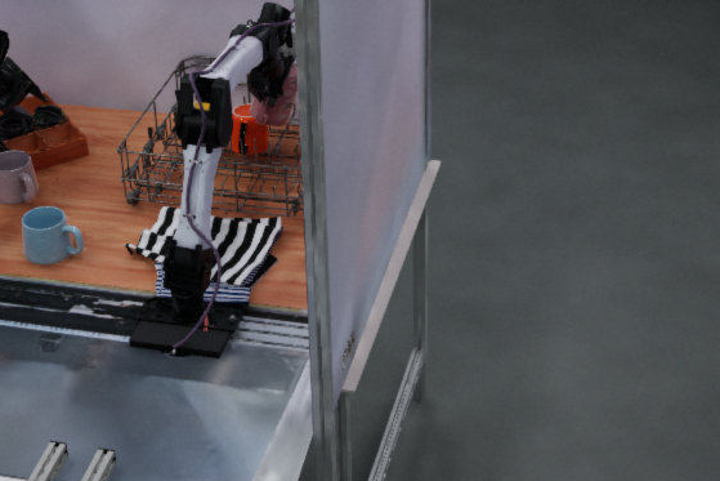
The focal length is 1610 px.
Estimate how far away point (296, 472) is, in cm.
273.9
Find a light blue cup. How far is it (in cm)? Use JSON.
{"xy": [45, 237], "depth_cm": 327.8}
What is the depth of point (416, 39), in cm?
337.8
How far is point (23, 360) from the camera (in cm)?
305.4
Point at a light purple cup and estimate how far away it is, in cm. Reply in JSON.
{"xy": [7, 181], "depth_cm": 348.4}
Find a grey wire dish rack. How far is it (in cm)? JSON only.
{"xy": [130, 196], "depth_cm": 344.9}
